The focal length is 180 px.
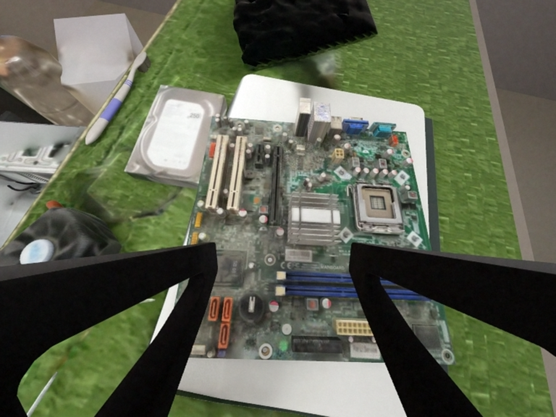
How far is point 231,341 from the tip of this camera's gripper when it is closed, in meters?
0.120

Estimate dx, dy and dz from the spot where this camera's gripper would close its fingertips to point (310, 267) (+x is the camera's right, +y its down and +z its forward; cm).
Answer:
(2.8, 3.5, 9.3)

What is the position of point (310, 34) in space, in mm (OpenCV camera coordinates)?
(56, -297, 315)

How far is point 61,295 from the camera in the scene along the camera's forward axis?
2.5 cm

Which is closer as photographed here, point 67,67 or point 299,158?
point 299,158

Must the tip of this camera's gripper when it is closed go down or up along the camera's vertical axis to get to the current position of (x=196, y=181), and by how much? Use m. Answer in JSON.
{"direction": "up", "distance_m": 0.054}

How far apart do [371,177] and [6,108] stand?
5.519 ft

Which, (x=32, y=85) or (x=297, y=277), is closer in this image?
(x=297, y=277)

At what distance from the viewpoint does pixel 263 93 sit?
0.245 metres

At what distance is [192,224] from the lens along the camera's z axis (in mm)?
182

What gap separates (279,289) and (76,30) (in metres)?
1.723

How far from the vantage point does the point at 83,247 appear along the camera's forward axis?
16.7 centimetres

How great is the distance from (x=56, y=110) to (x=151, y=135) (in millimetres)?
1260

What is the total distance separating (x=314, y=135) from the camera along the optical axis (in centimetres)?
21.1

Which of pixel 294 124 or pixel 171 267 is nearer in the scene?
pixel 171 267

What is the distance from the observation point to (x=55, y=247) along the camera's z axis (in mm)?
164

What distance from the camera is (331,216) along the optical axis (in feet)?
0.542

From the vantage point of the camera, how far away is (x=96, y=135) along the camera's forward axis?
0.246 metres

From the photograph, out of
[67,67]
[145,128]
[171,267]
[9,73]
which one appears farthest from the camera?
[67,67]

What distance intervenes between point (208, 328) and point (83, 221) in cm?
16.1

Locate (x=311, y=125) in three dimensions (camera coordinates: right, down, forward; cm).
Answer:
(3.7, -9.1, 20.3)

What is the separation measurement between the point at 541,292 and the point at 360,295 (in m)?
0.053

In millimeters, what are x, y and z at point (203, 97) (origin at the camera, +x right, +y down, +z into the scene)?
(-105, -157, 261)

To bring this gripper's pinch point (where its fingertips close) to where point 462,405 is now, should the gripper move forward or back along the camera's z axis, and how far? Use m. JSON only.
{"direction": "back", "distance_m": 0.039}

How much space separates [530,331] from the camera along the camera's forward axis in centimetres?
2.5

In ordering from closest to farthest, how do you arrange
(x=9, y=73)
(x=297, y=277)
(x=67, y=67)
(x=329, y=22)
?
(x=297, y=277) → (x=329, y=22) → (x=9, y=73) → (x=67, y=67)

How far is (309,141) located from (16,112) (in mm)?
1620
